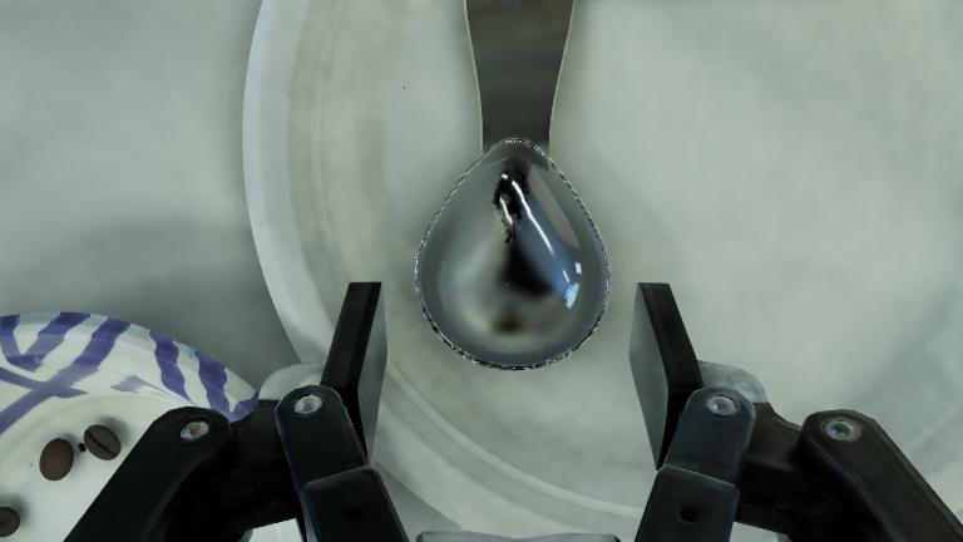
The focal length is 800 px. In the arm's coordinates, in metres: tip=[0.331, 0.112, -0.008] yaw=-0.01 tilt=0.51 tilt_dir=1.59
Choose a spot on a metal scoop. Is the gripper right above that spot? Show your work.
Metal scoop: at (473, 259)
Going straight down, the gripper lands at: (504, 299)
Offset right in the picture ~ -0.009 m
Offset up in the picture ~ 0.011 m
Picture right, in the arm's axes = (cos(yaw), sin(yaw)) = (cos(-0.01), sin(-0.01)) = (1.000, -0.010)
Picture up, in the arm's axes = (-sin(yaw), cos(yaw)) = (0.010, 1.000)
Move = offset right * picture right + offset up * picture up = -0.009 * (1.000, -0.010) + 0.011 * (0.010, 1.000) = (-0.009, 0.011) m
New position = tip + move = (0.331, 0.112) + (-0.009, 0.011) = (0.322, 0.123) m
Length of the move = sqrt((-0.009)**2 + 0.011**2) = 0.014 m
Lined up (within 0.02 m)? 0.014 < 0.02, so yes
